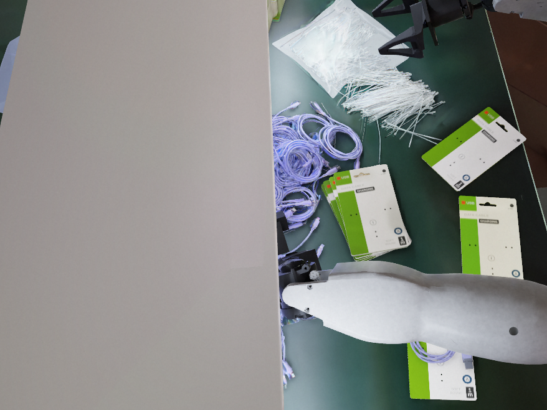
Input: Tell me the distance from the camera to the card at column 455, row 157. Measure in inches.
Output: 45.4 inches.
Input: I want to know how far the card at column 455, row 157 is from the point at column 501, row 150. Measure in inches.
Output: 3.5 inches.
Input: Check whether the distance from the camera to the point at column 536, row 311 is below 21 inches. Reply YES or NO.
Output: NO.
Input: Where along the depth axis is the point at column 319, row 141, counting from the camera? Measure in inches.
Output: 46.3 inches.
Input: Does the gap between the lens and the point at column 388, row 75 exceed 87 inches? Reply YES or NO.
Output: NO.
